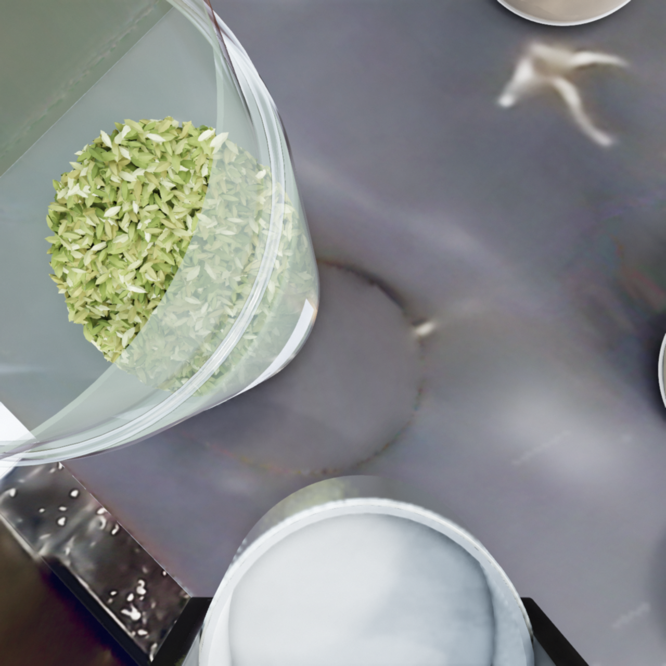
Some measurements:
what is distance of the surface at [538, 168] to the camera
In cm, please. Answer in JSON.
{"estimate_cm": 15}
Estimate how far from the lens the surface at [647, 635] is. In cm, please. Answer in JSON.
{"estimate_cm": 14}
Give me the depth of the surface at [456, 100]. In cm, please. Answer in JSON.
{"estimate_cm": 15}
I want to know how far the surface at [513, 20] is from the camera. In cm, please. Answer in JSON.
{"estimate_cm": 15}
